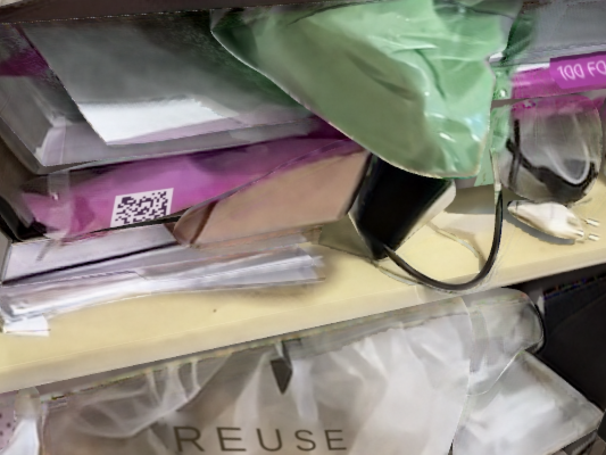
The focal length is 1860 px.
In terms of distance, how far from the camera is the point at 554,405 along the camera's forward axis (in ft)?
4.578

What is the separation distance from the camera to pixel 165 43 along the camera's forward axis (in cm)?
103.7

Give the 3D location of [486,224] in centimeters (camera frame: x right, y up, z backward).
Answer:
(12.3, 0.2, -125.0)

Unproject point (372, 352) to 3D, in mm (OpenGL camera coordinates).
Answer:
(44, -80, -1194)

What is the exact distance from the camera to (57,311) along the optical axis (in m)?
1.031

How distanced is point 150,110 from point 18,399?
18.8cm

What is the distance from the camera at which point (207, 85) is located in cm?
101.3

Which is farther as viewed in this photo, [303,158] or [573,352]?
[573,352]

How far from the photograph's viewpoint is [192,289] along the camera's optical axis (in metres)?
1.084

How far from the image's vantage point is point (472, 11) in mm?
1037

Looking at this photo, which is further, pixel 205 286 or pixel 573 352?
pixel 573 352

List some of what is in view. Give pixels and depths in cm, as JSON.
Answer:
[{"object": "beige flat package", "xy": [328, 185], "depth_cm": 108.2}]

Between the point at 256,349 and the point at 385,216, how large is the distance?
116mm

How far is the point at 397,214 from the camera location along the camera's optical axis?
44.89 inches

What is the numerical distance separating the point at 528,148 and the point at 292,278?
20.8 cm

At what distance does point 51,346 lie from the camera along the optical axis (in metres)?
1.002

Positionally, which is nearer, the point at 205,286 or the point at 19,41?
the point at 19,41

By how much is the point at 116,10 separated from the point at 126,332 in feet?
0.762
